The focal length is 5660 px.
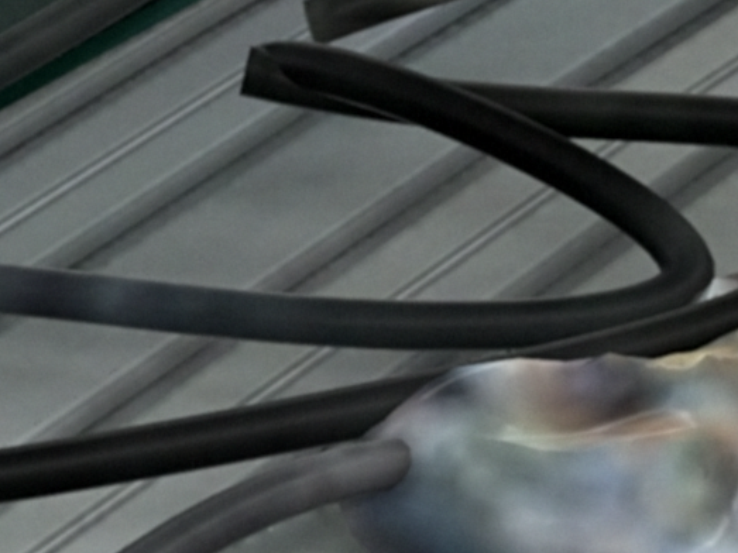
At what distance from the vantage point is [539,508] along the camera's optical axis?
1.896 ft

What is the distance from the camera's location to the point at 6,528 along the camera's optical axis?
609mm

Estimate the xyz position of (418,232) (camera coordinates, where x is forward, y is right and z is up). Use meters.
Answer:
(0.670, 0.006, 0.005)

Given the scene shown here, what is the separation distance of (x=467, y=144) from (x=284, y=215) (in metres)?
0.04

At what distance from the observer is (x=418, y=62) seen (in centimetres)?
71.3

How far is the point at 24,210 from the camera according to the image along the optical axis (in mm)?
681

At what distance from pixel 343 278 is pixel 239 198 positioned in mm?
26

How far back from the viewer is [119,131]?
27.51 inches

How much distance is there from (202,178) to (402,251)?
37 millimetres

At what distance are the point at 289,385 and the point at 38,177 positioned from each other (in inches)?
2.58

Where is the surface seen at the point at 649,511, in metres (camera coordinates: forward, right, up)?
(0.574, 0.028, -0.024)

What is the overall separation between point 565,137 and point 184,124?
0.243 feet

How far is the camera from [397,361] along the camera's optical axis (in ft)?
2.10

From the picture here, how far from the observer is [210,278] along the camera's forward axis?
661 mm

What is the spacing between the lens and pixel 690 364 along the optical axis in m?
0.59

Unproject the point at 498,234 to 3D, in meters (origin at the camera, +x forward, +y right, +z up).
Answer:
(0.669, 0.015, 0.005)

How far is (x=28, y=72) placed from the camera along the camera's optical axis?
0.70 meters
